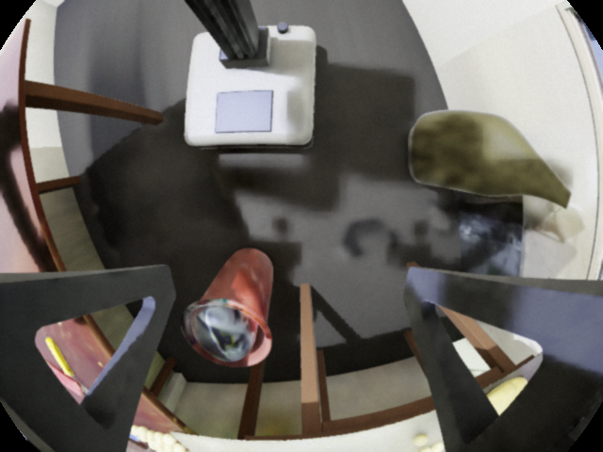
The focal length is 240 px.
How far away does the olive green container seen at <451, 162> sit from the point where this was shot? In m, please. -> 0.684 m
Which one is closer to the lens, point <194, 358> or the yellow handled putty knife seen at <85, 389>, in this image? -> the yellow handled putty knife seen at <85, 389>
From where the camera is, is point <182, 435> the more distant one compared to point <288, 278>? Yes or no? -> no
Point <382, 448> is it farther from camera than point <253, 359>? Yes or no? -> no
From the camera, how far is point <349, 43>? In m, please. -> 0.844 m
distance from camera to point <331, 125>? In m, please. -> 0.948 m
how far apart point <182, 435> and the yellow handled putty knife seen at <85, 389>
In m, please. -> 0.275 m
